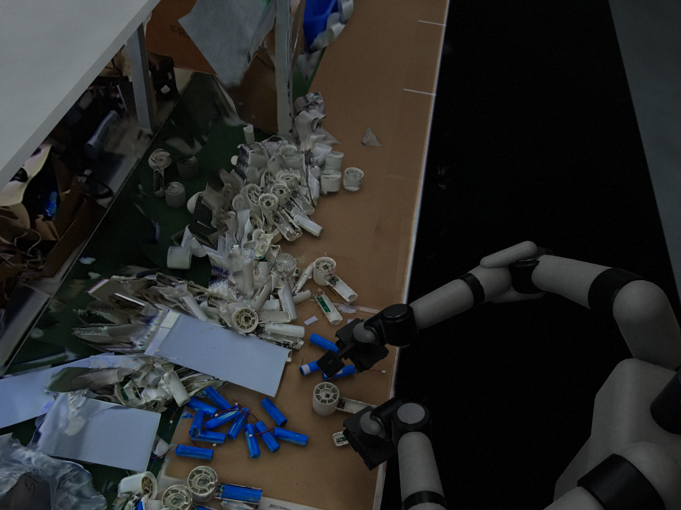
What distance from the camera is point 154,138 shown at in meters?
2.06

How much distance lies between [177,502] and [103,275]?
668mm

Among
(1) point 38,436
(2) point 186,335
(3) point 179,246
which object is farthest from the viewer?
(3) point 179,246

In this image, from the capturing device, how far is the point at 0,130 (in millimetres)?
863

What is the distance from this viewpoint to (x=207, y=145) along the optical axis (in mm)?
2062

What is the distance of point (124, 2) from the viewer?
1127 millimetres

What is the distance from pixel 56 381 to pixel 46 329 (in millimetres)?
212

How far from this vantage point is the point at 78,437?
1301 mm

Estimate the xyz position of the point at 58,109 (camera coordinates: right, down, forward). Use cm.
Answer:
(-39.5, -20.3, 91.7)

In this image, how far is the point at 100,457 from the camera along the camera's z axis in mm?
1278

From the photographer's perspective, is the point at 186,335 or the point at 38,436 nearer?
the point at 38,436

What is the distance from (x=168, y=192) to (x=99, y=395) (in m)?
0.67

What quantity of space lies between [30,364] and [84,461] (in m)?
0.29

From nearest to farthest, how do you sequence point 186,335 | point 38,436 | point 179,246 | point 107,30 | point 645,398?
1. point 645,398
2. point 107,30
3. point 38,436
4. point 186,335
5. point 179,246

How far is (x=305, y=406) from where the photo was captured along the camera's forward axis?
144.2 cm

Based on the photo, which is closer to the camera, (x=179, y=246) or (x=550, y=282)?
(x=550, y=282)

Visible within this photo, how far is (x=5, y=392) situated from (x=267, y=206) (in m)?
0.78

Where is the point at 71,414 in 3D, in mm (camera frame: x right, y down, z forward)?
(-547, 324, 1331)

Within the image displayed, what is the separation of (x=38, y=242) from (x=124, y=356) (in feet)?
1.38

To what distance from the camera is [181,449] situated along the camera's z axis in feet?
4.34

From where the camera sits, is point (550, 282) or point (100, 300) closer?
point (550, 282)

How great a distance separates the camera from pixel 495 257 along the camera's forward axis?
4.095ft

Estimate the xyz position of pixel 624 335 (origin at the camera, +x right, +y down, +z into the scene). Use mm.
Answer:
(449, 127, 1038)
